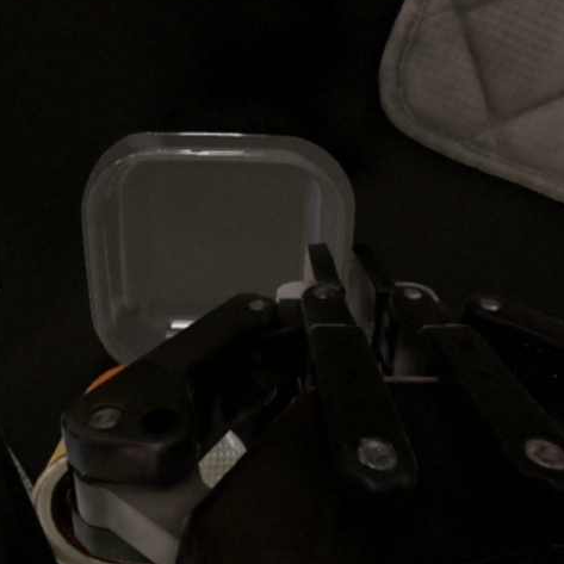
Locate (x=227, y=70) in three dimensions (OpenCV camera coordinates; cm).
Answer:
(-2.5, -9.7, 20.0)

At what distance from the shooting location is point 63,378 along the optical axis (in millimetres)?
269

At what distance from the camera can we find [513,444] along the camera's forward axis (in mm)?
78

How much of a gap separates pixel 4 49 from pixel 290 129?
0.442 ft

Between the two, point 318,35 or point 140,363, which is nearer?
point 140,363

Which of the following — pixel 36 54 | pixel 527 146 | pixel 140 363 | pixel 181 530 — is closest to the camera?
pixel 181 530

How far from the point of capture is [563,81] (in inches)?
7.88

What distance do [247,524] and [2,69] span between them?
217 millimetres

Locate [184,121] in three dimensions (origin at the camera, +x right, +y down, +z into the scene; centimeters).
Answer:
(-4.6, -7.7, 20.9)

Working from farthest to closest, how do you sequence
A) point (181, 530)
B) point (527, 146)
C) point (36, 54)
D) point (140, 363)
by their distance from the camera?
point (527, 146)
point (36, 54)
point (140, 363)
point (181, 530)

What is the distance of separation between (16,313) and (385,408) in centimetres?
23.1

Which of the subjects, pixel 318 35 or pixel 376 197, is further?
pixel 376 197

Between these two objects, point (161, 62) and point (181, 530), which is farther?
point (161, 62)

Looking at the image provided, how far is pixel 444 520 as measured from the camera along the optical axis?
0.239ft

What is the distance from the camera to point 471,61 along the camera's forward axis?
0.196m

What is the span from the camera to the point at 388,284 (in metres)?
0.140

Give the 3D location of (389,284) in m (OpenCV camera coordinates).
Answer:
(0.031, 0.000, 0.140)

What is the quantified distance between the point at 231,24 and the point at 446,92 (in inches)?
3.94

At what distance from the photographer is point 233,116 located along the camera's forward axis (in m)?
0.209

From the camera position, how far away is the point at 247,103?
0.207 metres

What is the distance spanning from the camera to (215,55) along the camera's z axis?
0.197 meters

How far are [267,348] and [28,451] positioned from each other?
0.792 ft
